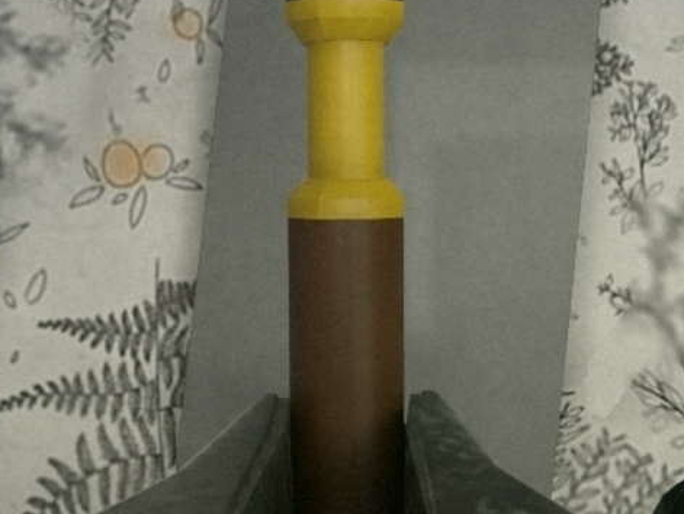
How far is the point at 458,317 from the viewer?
0.979 ft

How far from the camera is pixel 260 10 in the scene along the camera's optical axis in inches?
12.05

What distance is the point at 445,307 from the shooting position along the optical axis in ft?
0.980

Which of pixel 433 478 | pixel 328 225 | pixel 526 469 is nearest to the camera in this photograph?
pixel 433 478

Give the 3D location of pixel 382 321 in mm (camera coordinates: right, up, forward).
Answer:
(4, -7, 115)

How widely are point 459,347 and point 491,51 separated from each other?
7.9 cm

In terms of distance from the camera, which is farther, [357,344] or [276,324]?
[276,324]

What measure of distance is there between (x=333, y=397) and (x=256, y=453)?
0.021m

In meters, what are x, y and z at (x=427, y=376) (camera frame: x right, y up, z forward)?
(0.023, -0.032, 0.299)

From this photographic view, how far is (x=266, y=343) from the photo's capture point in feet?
0.994

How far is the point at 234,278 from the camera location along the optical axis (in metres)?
0.304

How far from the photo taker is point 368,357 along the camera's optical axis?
11.4cm

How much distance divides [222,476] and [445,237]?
0.712 feet

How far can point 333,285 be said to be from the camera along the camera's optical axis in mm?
114

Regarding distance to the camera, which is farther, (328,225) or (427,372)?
(427,372)

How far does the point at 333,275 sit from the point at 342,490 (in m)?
0.022

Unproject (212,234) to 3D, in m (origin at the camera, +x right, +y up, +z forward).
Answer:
(-0.035, 0.006, 0.305)

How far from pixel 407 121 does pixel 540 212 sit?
0.141ft

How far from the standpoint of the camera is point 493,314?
0.976 ft

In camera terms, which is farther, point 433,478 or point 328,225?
point 328,225

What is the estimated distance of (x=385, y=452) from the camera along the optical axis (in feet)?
0.383

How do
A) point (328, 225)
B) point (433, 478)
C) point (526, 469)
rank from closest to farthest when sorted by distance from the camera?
point (433, 478)
point (328, 225)
point (526, 469)

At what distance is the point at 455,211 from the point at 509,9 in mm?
56
